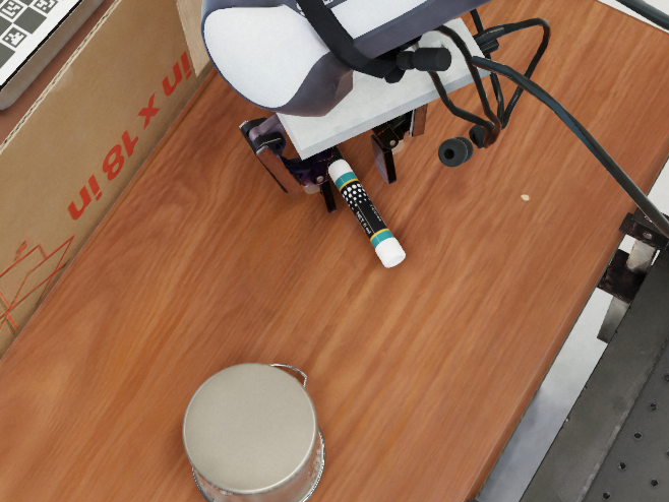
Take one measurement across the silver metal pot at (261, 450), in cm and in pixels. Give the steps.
Real span ≈ 8.9 cm
Edges: (191, 467), (322, 432)
Span in pixels = sqrt((322 - 191)^2 + (467 - 432)^2) = 136 px
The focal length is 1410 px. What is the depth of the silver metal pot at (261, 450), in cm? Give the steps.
Depth = focal length * real span / span in pixels = 1410 * 8.9 / 136 = 92.3 cm
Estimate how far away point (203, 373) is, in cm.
102.7
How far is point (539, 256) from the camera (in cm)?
106.3
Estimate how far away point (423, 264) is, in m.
1.061
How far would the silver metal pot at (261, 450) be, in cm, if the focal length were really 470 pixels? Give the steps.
Depth = focal length * real span / span in pixels = 470 * 8.9 / 136 = 30.8 cm
